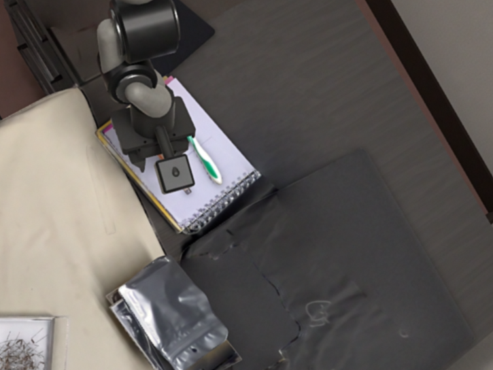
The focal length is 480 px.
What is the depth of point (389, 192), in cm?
88.7
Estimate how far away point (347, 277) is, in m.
0.830
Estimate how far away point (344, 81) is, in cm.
89.7
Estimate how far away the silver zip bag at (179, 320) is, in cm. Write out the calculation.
True span ≈ 14.8 cm
Edges: (141, 269), (205, 355)
Apparent span = sqrt((205 - 141)^2 + (355 - 269)^2) = 107 px
Depth = focal length * true span / apparent span = 480 * 14.8 / 107 = 66.4 cm
